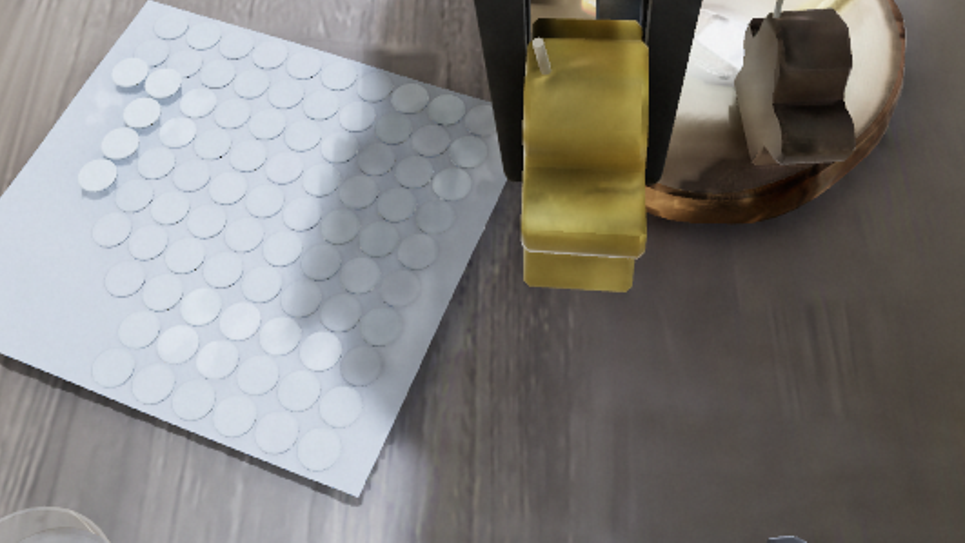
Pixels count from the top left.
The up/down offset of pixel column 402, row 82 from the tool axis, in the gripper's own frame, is 4.0 centimeters down.
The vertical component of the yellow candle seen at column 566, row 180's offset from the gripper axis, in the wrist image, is 0.2 centimeters up.
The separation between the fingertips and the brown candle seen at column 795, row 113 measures 18.3 centimeters.
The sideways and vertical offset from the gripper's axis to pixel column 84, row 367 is 9.6 centimeters to the left and 8.5 centimeters down.
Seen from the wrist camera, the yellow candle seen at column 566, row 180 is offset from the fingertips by 1.0 centimeters to the right.
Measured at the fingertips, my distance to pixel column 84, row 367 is 20.7 centimeters.
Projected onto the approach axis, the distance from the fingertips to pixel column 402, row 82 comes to 23.3 centimeters.
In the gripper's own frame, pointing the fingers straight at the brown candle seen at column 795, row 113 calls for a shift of 7.0 centimeters to the right and 2.3 centimeters down.
